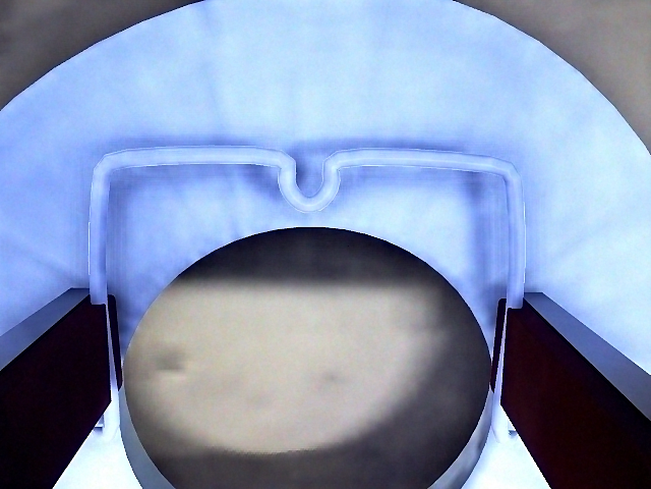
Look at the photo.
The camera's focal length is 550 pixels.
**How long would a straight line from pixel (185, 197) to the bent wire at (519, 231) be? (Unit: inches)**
2 inches

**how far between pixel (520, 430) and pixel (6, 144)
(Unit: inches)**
3 inches

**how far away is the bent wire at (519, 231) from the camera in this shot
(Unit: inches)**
3 inches

